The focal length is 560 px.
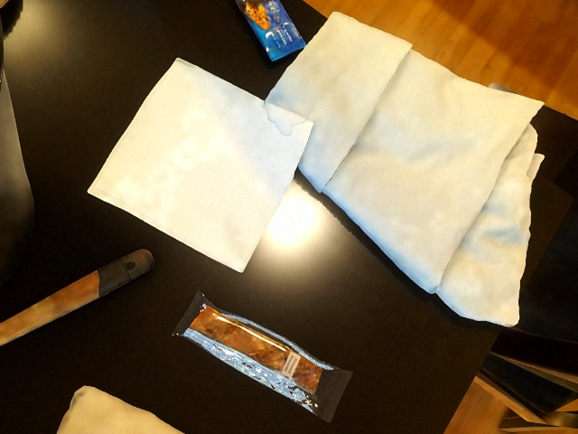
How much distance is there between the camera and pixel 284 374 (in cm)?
48.5

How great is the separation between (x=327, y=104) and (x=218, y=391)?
289mm

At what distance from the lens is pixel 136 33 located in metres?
0.575

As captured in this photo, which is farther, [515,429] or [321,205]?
[515,429]

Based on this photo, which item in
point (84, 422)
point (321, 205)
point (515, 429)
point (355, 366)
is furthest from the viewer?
point (515, 429)

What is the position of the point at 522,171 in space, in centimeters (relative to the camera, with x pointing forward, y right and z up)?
(56.0, 23.6, 4.6)

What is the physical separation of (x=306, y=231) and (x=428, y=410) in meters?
0.204

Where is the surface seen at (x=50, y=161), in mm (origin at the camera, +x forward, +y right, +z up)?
(525, -226, 53)

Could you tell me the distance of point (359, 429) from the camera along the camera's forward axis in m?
0.505

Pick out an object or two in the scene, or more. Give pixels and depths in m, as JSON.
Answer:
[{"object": "wooden spoon", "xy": [58, 308], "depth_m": 0.481}, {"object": "small blue packet", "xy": [283, 40], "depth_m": 0.585}, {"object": "white paper napkin", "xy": [219, 186], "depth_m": 0.544}, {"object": "white folded cloth", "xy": [401, 171], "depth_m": 0.555}, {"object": "wrapped brown snack bar", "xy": [205, 325], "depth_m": 0.485}]

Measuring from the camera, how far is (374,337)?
53.0cm

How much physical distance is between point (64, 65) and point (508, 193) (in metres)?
0.459

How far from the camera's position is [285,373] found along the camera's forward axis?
1.591 feet

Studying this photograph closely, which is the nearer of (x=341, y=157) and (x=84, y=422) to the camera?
(x=84, y=422)

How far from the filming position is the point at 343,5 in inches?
60.33

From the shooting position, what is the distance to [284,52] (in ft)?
1.912

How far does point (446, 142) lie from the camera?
57.2cm

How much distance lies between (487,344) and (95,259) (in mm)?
384
